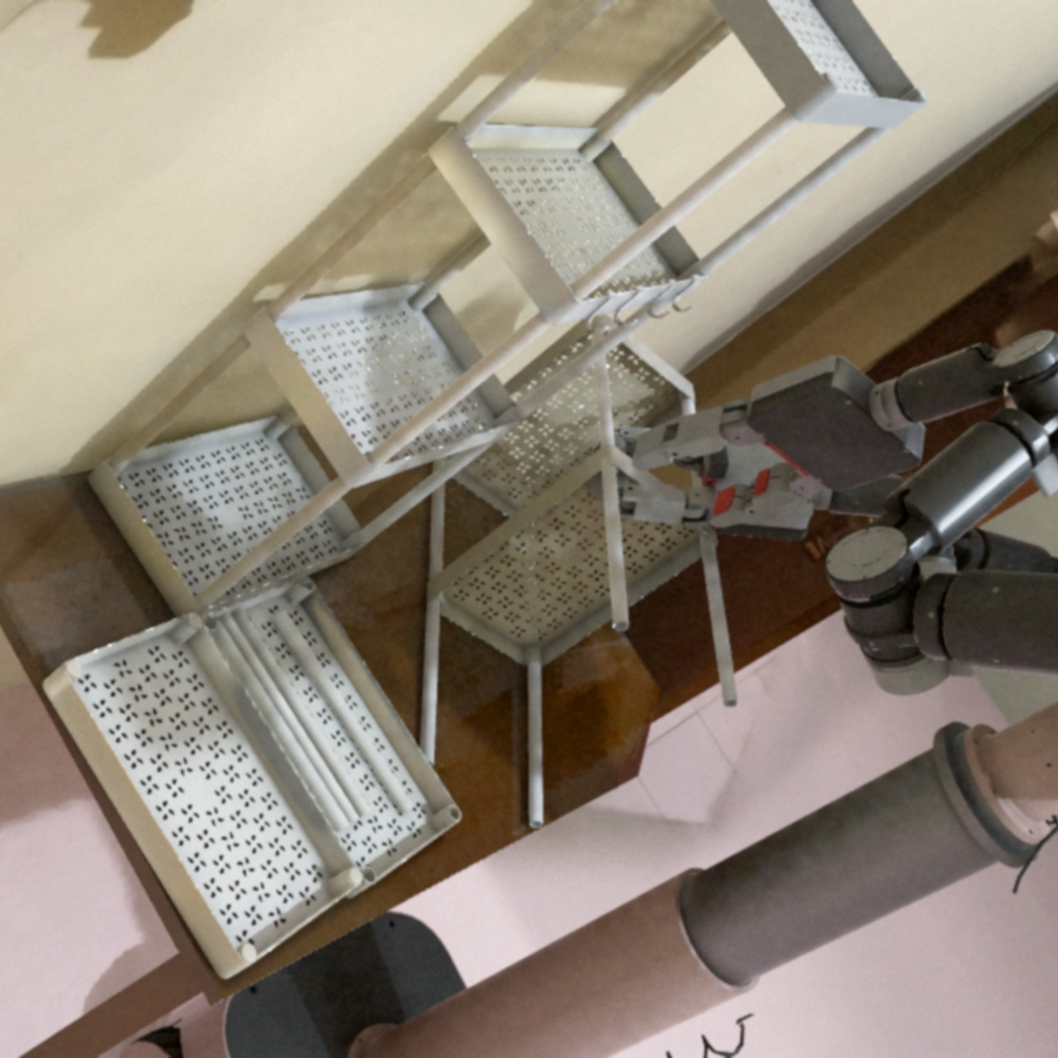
Q1. For the log: distance between the tall white shelf rack near (758, 29) and the empty white tray near (298, 814) (feet)? Just the number.
A1. 2.8

Q2. Let me know the length of the empty white tray near (298, 814). Give it in feet. Just the number.
A2. 1.1

Q3. Tell me the distance from the viewpoint to the empty white tray near (298, 814). Give it in feet. Just the number.
A3. 5.0

Q4. Which one is more distant from the lens: the tall white shelf rack or the white rod near (405, 806)?
A4. white rod

